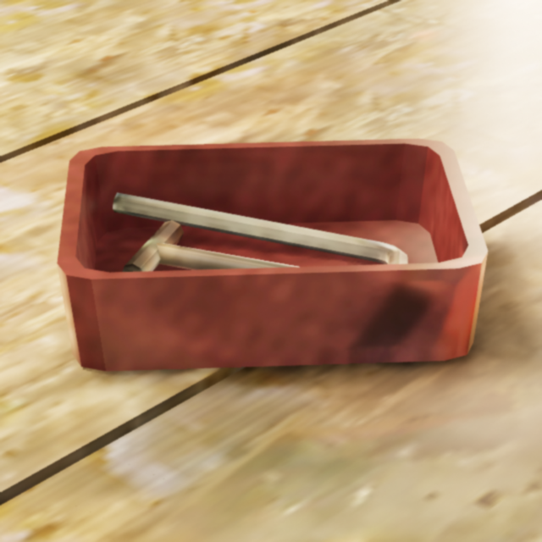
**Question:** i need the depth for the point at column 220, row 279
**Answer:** 44.5 cm

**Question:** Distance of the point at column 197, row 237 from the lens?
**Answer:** 51.5 cm

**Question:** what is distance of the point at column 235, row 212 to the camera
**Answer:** 52.1 cm

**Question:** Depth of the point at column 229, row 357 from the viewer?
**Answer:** 45.8 cm

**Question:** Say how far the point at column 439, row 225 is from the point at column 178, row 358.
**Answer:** 9.1 cm

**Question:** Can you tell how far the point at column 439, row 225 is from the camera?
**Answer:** 50.1 cm

